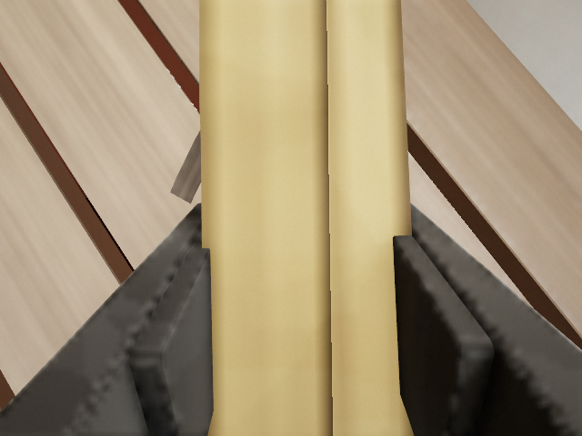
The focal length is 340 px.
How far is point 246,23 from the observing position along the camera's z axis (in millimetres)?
53

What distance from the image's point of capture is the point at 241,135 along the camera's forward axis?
0.053 metres

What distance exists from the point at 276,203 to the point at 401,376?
32 mm

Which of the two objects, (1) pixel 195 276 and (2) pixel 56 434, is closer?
(2) pixel 56 434

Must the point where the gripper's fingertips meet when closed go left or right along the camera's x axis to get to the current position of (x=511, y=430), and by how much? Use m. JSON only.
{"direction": "right", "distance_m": 0.017}

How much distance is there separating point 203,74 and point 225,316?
0.123ft

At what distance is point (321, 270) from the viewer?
0.052m

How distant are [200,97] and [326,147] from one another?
2.1cm

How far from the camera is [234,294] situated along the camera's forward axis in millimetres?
52

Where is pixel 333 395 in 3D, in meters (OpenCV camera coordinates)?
(0.007, 0.028, 0.053)

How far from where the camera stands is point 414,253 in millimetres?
48

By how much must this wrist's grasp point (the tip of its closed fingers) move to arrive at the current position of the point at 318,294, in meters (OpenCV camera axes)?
(0.002, 0.004, -0.022)

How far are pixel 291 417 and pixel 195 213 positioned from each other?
38mm

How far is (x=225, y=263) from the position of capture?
0.052 meters

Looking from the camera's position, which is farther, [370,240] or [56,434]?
[370,240]

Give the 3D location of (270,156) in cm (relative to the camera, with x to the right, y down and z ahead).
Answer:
(-0.3, -0.9, 5.3)

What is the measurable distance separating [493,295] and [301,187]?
0.094ft

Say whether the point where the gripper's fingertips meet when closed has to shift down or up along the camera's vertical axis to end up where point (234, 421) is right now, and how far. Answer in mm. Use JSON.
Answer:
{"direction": "down", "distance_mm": 23}

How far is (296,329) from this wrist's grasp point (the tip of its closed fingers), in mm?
24

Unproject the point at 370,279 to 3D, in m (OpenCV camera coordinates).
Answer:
(0.013, 0.010, 0.054)

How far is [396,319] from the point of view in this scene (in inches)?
2.10

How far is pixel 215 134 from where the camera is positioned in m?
0.053

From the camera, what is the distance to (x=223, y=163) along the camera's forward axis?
53 millimetres

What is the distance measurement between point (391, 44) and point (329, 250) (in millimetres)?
35
